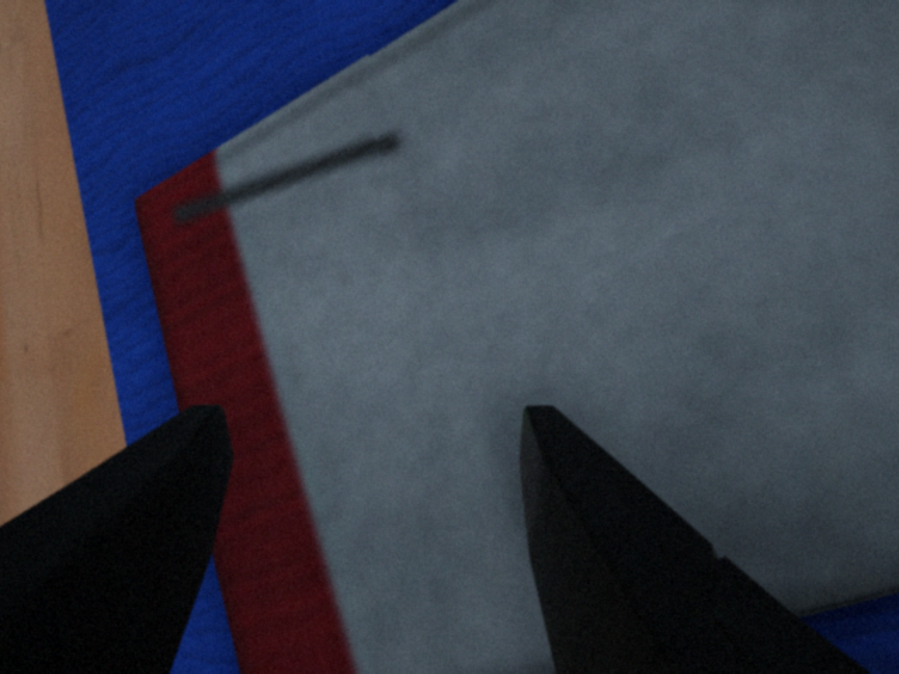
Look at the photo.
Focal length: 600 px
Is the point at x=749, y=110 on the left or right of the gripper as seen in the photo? Right.
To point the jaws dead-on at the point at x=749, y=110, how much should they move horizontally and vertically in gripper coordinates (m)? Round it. Right by 0.07m, then up by 0.04m.
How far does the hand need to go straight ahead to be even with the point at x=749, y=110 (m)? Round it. About 0.06m.
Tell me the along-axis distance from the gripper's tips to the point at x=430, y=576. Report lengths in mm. About 22mm.
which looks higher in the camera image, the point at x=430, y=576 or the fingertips The fingertips.
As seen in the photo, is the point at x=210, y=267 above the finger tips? Yes.
